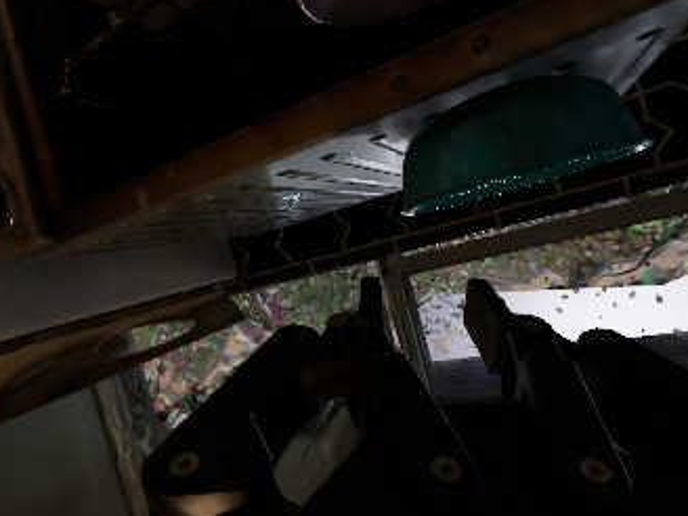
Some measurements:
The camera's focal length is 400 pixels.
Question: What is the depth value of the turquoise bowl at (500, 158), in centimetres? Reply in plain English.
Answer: Close to 15.0 cm.

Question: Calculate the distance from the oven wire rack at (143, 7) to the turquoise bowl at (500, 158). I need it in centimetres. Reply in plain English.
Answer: approx 21.0 cm

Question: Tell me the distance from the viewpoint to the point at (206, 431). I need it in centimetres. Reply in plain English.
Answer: It's about 8.2 cm away.

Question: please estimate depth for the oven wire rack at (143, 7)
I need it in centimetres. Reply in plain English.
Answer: Roughly 22.2 cm.

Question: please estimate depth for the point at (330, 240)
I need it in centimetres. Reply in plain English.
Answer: Roughly 66.4 cm from the viewpoint.

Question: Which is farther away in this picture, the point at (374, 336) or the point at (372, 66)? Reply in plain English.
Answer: The point at (372, 66) lies farther out.

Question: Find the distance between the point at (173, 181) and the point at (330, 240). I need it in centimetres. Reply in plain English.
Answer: Around 45.5 cm.

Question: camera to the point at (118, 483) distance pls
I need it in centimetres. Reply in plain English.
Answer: 100.2 cm.

